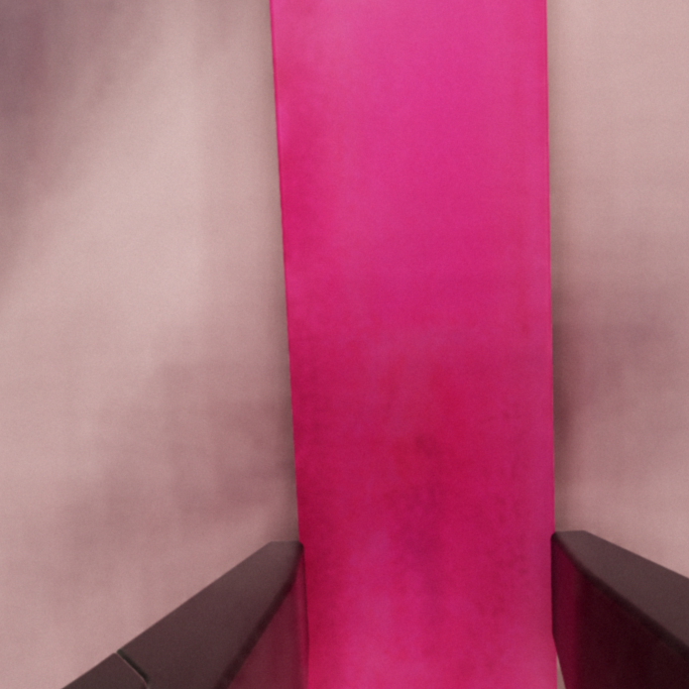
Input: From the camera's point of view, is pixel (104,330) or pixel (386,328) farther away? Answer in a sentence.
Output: For pixel (386,328) versus pixel (104,330), the deeper object is pixel (104,330).
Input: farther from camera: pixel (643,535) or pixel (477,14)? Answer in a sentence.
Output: Ranking pixel (643,535) and pixel (477,14) by depth, the farther comes out as pixel (643,535).
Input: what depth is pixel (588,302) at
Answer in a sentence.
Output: In camera coordinates, pixel (588,302) has a depth of 4.8 in.
